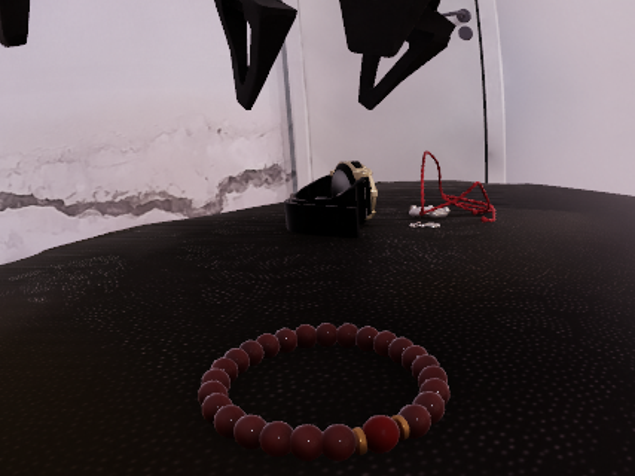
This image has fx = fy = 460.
The red bead bracelet at pixel x=341, y=441 has a depth from the camera of 8 centimetres.
The spot at x=362, y=338 is at a depth of 13 centimetres.
From the viewpoint of this photo, the red cord necklace at pixel x=433, y=210 is 35 centimetres away.
In this image, the depth of the spot at x=634, y=11 is roughly 111 centimetres.
In this image, the depth of the spot at x=336, y=17 is roughly 182 centimetres.
Between the spot at x=553, y=2 and the spot at x=399, y=136, the one closer to the camera is the spot at x=553, y=2.
From the lens, the spot at x=314, y=24 is about 190 centimetres away.
The camera sees the spot at x=318, y=89 at a depth of 196 centimetres.
